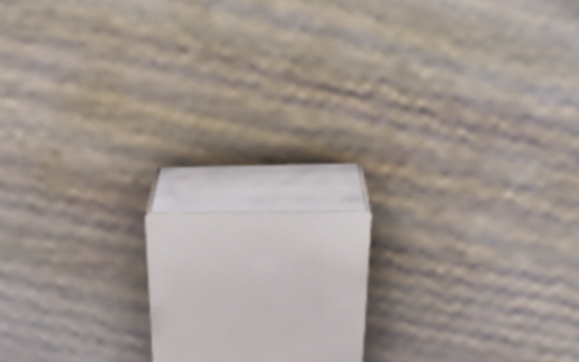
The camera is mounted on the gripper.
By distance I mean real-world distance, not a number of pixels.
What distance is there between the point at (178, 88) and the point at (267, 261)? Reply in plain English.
The straight-line distance between the point at (178, 88) and the point at (267, 261) is 0.028m.
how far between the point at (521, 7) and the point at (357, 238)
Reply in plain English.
In the real scene, the point at (521, 7) and the point at (357, 238) are separated by 0.039m, point to point.
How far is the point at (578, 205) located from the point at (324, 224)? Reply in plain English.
The real-world distance between the point at (578, 205) and the point at (324, 224) is approximately 0.042m.
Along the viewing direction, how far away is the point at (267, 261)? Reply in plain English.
Seen from the camera, the point at (267, 261) lies at a depth of 0.168m.
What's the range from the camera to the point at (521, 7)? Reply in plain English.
The camera is separated from the point at (521, 7) by 0.169m.
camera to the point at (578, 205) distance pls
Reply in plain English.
The picture puts the point at (578, 205) at a depth of 0.183m.
